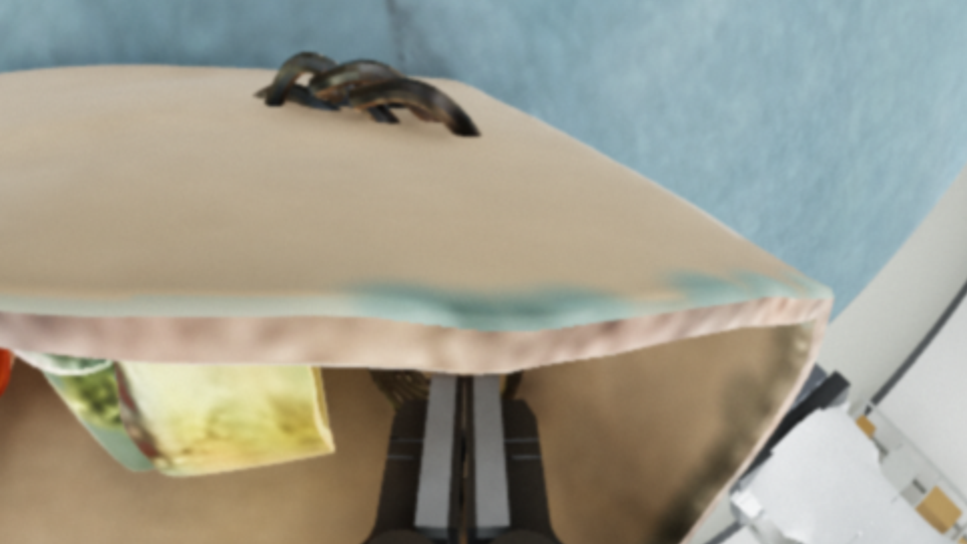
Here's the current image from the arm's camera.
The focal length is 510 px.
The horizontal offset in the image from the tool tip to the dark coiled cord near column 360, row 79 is 1.9 centimetres to the left.
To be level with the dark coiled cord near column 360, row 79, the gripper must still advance 2.1 centimetres.
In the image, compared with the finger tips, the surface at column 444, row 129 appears higher.
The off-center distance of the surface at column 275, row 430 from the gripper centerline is 4.8 centimetres to the left.
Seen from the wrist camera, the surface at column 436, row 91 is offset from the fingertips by 0.5 centimetres to the left.
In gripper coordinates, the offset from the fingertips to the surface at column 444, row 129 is 0.4 centimetres to the left, 5.5 centimetres up and 2.3 centimetres forward.
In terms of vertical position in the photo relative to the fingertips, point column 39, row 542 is further down.
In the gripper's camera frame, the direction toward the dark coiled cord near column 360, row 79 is up.
